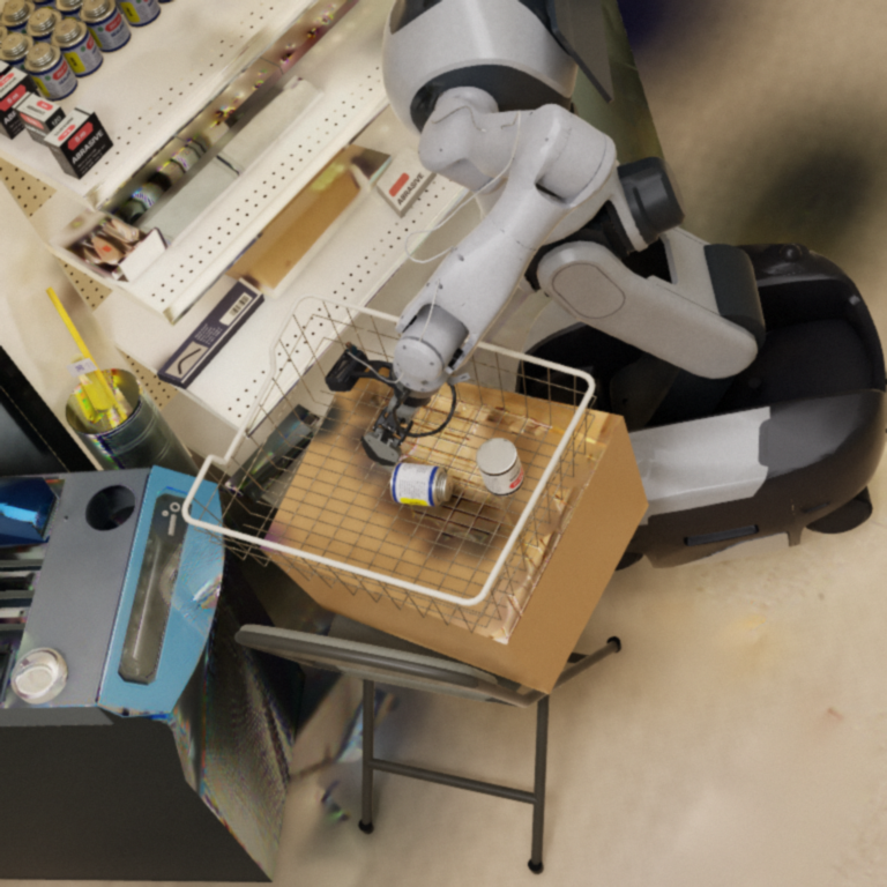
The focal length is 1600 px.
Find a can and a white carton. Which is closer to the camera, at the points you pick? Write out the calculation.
Can: pixel (60, 82), depth ≈ 281.2 cm
White carton: pixel (401, 191), depth ≈ 340.5 cm
Depths: 281.2 < 340.5
Closer to the camera: can
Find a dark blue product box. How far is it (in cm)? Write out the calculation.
Pixel: (174, 373)
Edge pixels: (169, 383), (254, 287)
Span in pixels = √((254 − 169)² + (383 − 287)²) = 128 px
Real span ≈ 26.9 cm
Distance from the camera = focal length × real span ÷ span in pixels = 1600 × 26.9 ÷ 128 = 336.2 cm
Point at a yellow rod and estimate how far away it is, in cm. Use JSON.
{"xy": [91, 370], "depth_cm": 315.0}
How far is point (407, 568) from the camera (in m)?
2.60
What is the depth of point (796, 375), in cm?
322.8
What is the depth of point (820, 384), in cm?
320.1
